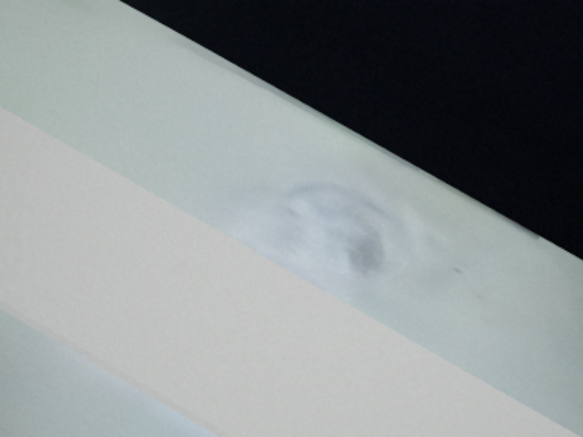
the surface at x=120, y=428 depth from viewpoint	2.90 m.
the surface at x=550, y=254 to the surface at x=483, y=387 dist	1.14 m.
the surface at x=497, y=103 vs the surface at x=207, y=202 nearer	The surface at x=207, y=202.
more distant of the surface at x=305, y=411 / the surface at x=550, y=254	The surface at x=550, y=254.
